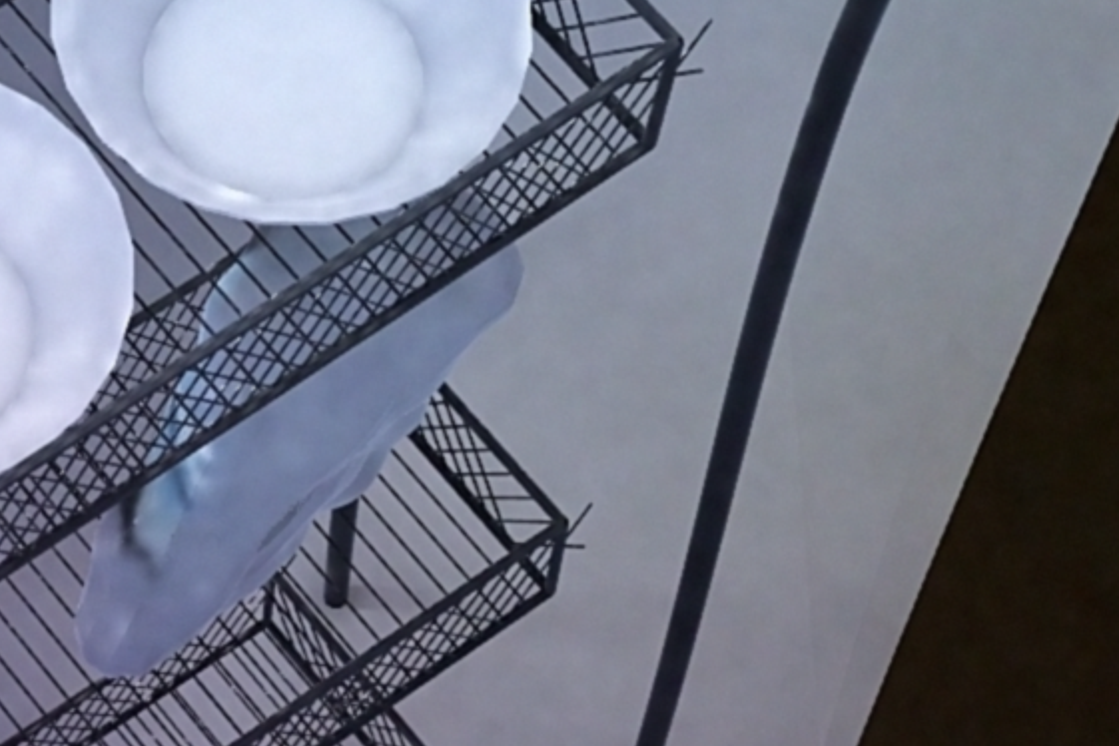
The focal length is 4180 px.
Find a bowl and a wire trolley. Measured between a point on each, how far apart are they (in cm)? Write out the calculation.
Bowl: at (306, 60), depth ~ 141.8 cm
Wire trolley: at (338, 569), depth ~ 221.9 cm
Gap across the image ~ 19.5 cm
Depth gap = 221.9 - 141.8 = 80.1 cm
Straight-line distance = sqrt(gap across the image**2 + depth gap**2) = sqrt(19.5**2 + 80.1**2) = 82.4 cm
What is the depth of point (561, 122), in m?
1.348
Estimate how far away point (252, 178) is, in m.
1.395
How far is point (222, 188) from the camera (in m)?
1.381
